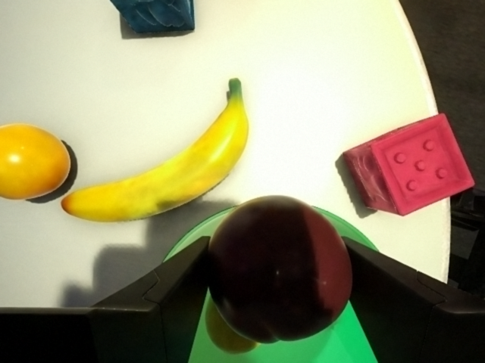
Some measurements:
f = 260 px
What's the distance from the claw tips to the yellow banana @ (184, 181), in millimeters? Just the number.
104

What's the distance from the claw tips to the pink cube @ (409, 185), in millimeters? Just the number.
123

